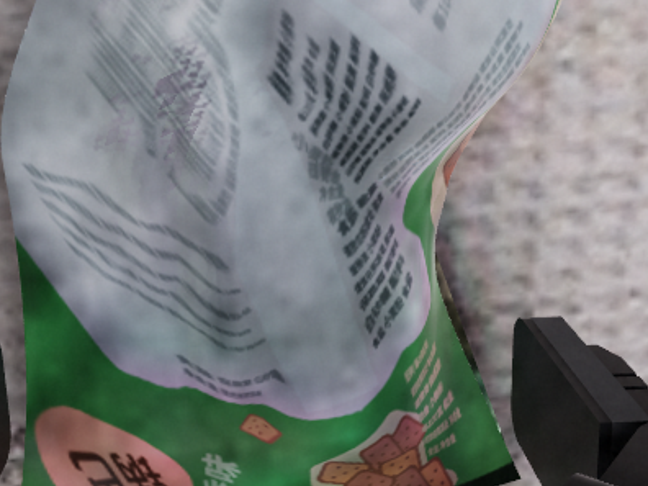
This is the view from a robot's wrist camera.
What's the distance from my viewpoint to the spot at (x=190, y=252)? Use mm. 157 mm
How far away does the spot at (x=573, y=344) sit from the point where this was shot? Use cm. 13.5 cm
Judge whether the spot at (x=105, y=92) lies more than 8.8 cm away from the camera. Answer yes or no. yes
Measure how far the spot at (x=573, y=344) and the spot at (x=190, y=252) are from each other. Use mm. 66 mm
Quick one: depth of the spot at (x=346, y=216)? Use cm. 16.0 cm
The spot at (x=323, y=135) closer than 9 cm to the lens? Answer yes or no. no
